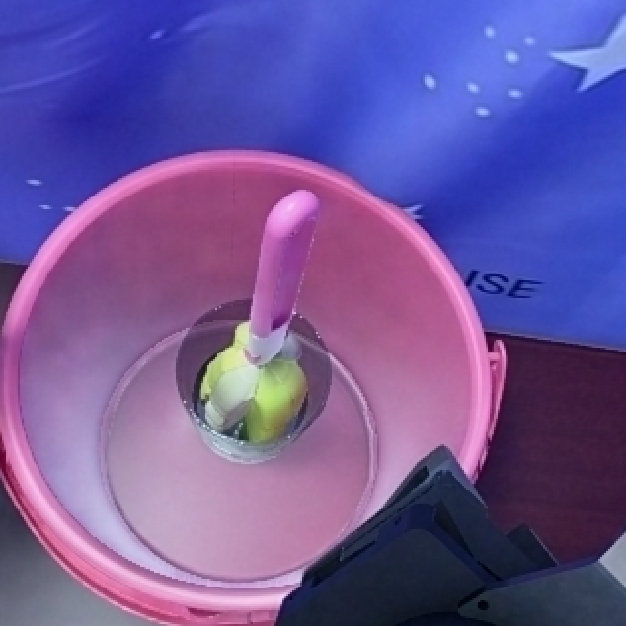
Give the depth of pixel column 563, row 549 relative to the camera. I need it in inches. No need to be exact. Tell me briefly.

Around 23 in.

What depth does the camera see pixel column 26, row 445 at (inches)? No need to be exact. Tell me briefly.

Close to 16 in.

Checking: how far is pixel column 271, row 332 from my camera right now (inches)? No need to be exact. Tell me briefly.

16 in from the camera.

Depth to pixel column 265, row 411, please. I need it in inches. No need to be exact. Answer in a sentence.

That's 19 in.

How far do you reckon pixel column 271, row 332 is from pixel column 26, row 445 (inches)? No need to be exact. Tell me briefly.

Somewhere around 4 in.

